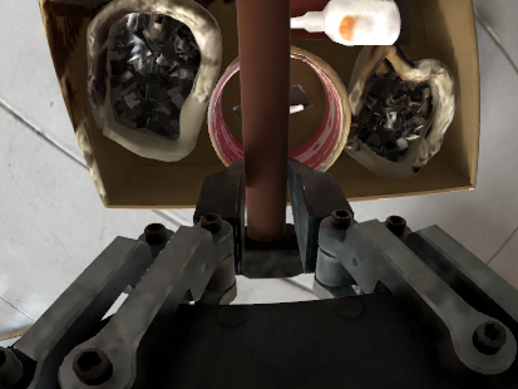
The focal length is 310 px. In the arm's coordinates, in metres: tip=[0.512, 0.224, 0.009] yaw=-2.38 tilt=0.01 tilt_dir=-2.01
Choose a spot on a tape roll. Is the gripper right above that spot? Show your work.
Tape roll: pixel (321, 148)
Where the gripper would land: (259, 118)
Error right in the image: about 0.041 m
Error up in the image: about -0.018 m
Image right, in the arm's axes = (cos(yaw), sin(yaw)) = (cos(-2.38), sin(-2.38)) = (-0.724, -0.690)
Image up, in the arm's axes = (-sin(yaw), cos(yaw)) = (0.690, -0.724)
Move = error right * image right + error up * image up = 0.041 * (-0.724, -0.690) + (-0.018) * (0.690, -0.724) = (-0.042, -0.015) m
Target = tip + move = (0.512, 0.224) + (-0.042, -0.015) = (0.470, 0.209) m
Length of the move = sqrt((-0.042)^2 + (-0.015)^2) = 0.045 m
Lined up (within 0.02 m)? 0.045 >= 0.02, so no
